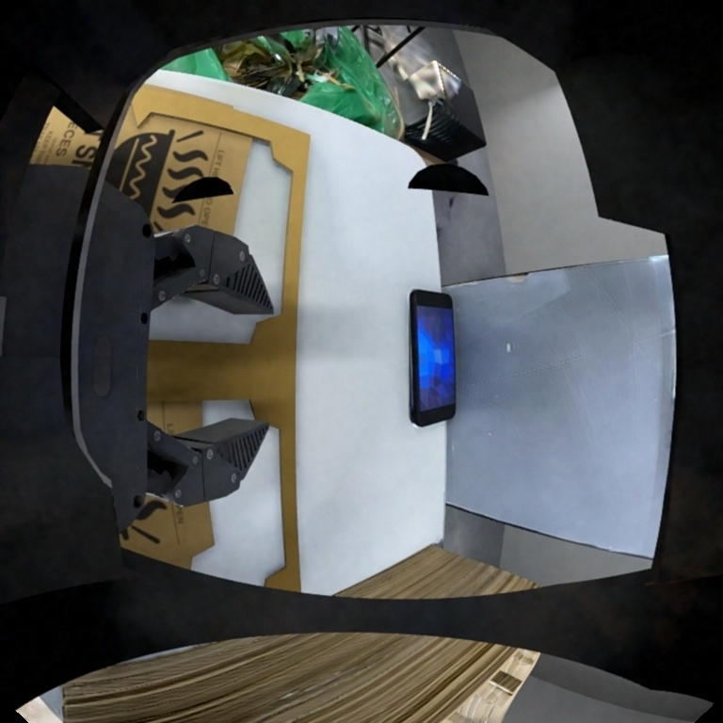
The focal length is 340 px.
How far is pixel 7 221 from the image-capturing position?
0.042ft

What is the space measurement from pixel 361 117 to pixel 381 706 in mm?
1120

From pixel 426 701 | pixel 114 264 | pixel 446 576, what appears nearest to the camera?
pixel 114 264

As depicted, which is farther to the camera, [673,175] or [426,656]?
[426,656]

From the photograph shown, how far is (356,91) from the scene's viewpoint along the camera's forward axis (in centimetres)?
71.8

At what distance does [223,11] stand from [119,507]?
91 mm

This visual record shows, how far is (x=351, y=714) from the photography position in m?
0.166

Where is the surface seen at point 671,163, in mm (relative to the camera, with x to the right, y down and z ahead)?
(18, -12, 11)

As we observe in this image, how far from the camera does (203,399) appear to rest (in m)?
0.250

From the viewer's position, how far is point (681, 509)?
0.034 ft

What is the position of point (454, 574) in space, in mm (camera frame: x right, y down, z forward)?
(118, 270, 360)

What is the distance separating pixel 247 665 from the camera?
0.219 metres

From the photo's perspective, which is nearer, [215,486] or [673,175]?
[673,175]

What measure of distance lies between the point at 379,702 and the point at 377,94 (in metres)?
1.377

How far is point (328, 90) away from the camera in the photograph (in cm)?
70.0

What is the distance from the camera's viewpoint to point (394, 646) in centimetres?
24.8

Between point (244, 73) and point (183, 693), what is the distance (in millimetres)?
1188
